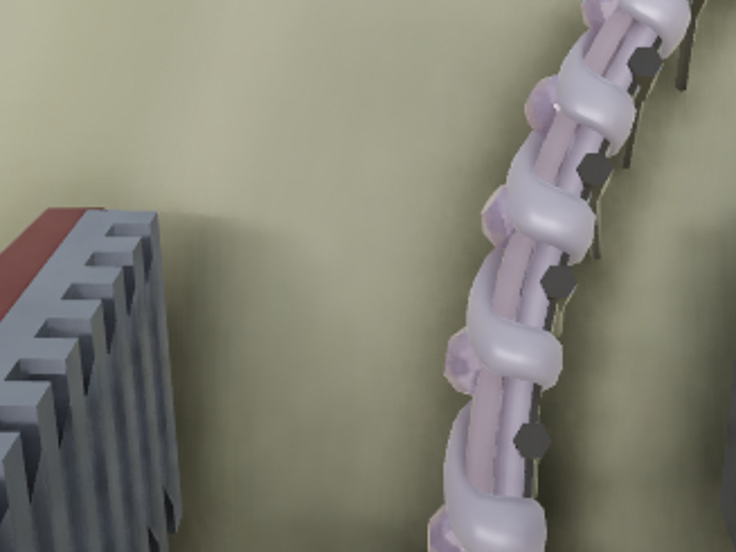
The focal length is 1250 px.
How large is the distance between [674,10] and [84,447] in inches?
1.65

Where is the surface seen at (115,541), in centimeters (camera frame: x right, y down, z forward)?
(-1.2, 1.3, 6.2)

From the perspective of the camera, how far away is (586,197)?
0.071 metres

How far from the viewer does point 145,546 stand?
0.224 feet

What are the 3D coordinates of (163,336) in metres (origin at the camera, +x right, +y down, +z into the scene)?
(-0.012, 0.003, 0.072)

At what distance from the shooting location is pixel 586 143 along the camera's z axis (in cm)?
7.2

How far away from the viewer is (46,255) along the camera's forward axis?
65 millimetres

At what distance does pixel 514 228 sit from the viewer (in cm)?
7.0

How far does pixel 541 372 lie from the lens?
68mm

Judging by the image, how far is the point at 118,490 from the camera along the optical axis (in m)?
0.062

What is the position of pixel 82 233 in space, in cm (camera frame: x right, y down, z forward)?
(-1.5, -0.2, 6.7)

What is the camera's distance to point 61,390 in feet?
0.177

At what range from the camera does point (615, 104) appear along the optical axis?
0.071 metres
